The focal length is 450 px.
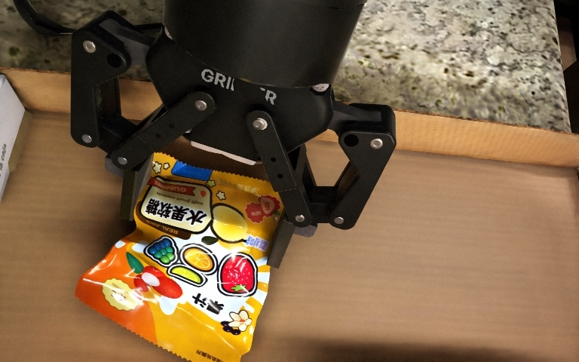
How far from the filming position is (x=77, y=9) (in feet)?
1.057

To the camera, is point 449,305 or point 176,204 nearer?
point 176,204

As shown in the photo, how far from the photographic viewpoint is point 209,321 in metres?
0.248

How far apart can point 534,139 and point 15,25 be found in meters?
0.365

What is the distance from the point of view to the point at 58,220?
0.263 m

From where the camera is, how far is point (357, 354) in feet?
0.864

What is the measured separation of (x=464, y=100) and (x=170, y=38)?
0.253m

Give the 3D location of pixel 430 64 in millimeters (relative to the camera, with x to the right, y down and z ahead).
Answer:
(113, -94, 362)

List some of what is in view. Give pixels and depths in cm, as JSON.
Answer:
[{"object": "yellow snack packet", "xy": [200, 246], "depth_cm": 23.9}]

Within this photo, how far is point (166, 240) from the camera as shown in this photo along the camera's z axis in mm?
238

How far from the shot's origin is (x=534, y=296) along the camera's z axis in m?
0.298

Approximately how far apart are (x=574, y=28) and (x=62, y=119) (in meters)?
1.913

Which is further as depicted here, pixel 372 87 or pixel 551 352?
pixel 372 87

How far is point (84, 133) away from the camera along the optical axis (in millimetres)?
212

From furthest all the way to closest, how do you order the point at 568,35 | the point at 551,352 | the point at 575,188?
1. the point at 568,35
2. the point at 575,188
3. the point at 551,352

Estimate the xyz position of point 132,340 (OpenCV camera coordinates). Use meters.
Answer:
(-0.086, 0.087, 0.246)

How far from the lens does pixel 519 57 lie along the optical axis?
0.383m

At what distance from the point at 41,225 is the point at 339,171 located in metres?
0.186
